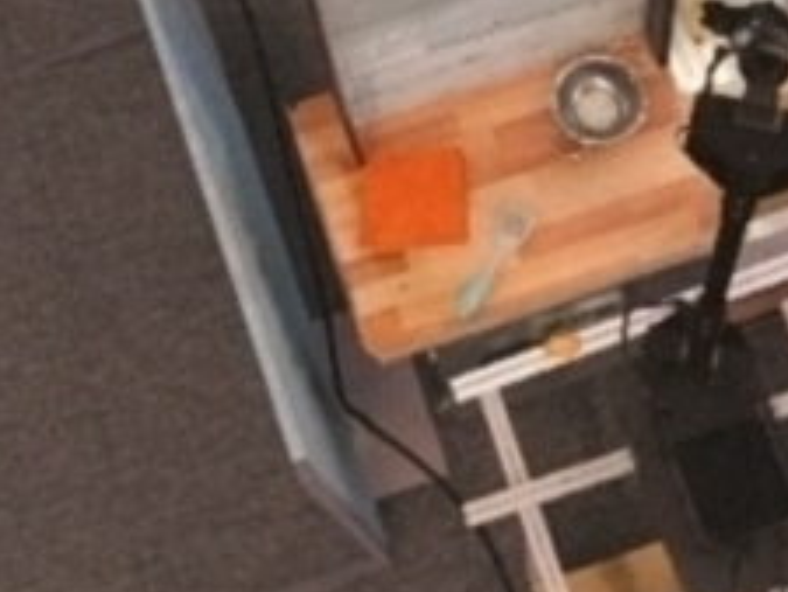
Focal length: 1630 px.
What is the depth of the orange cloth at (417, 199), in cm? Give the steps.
True size ≈ 10.2 cm
Edge pixels: (365, 203), (465, 196)
Size in the image = √((465 − 365)² + (203 − 196)²) = 100 px
Depth = focal length × true size ÷ size in the image = 1630 × 10.2 ÷ 100 = 166.3 cm
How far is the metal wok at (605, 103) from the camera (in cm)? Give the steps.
True size ≈ 9.6 cm
Edge pixels: (553, 111), (647, 97)
Size in the image = √((647 − 553)² + (111 − 97)²) = 95 px
Depth = focal length × true size ÷ size in the image = 1630 × 9.6 ÷ 95 = 164.7 cm
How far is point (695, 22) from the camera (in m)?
1.69
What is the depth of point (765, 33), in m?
1.42
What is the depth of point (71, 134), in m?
2.27
